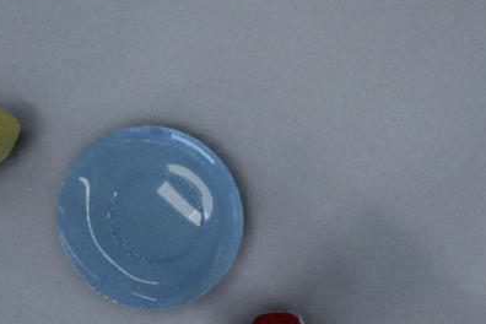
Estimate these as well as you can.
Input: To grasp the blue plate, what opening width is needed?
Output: About 3.7 in
